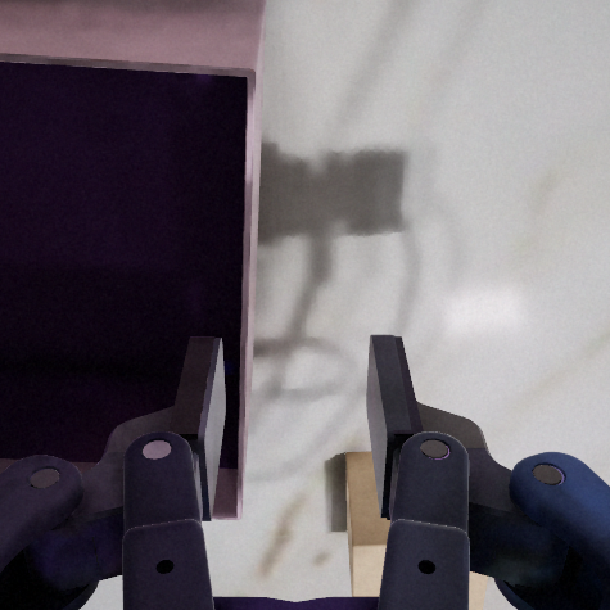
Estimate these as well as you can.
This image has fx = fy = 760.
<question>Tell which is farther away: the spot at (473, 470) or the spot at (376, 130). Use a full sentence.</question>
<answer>Between the spot at (473, 470) and the spot at (376, 130), the object deeper in the scene is the spot at (376, 130).</answer>
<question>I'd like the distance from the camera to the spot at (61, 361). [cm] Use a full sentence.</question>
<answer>In camera coordinates, the spot at (61, 361) has a depth of 28.8 centimeters.</answer>
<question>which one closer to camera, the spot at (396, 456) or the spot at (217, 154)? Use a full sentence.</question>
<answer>Out of the spot at (396, 456) and the spot at (217, 154), closest to the camera is the spot at (396, 456).</answer>
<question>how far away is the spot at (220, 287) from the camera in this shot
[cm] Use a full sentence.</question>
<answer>The z-distance from the camera to the spot at (220, 287) is 26.8 centimeters.</answer>
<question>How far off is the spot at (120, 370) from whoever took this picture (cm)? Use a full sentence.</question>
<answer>The distance between the lens and the spot at (120, 370) is 29.0 centimeters.</answer>
